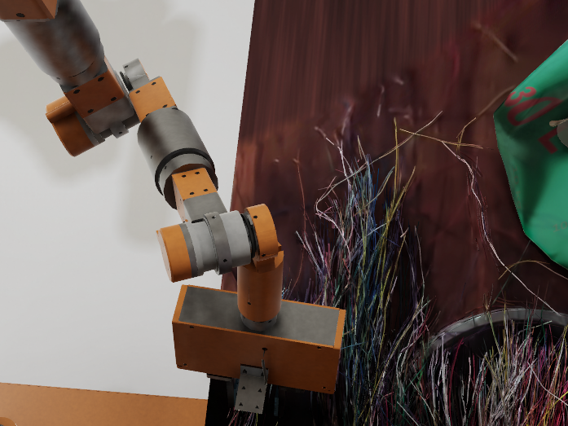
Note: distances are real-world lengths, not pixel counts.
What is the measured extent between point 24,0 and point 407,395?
57.3 cm

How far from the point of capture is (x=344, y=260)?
117.7 cm

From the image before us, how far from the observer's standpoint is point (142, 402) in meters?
1.62

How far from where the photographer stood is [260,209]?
874 mm

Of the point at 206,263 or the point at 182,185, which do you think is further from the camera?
the point at 182,185

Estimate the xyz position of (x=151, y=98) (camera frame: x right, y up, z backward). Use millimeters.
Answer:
(-131, 115, -1054)

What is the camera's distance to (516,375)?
43.65 inches

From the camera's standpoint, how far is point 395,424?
43.25 inches

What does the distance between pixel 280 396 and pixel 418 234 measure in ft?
0.86

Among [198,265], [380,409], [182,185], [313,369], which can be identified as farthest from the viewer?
[380,409]

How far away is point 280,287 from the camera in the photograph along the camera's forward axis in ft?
3.08

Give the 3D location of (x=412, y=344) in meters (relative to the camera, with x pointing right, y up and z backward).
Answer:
(0.137, -0.141, -1.138)

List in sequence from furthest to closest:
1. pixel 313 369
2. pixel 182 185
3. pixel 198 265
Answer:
pixel 313 369 > pixel 182 185 > pixel 198 265

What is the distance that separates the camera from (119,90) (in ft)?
3.44

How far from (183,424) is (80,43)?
0.82 metres

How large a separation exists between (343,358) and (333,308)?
156mm

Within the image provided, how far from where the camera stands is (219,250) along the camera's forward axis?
854 millimetres

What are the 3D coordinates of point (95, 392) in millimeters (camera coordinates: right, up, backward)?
(-291, -278, -1631)

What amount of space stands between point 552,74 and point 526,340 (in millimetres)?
280

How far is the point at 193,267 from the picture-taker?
85.6cm

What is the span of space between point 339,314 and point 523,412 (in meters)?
0.25

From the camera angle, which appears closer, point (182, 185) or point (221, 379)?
point (182, 185)
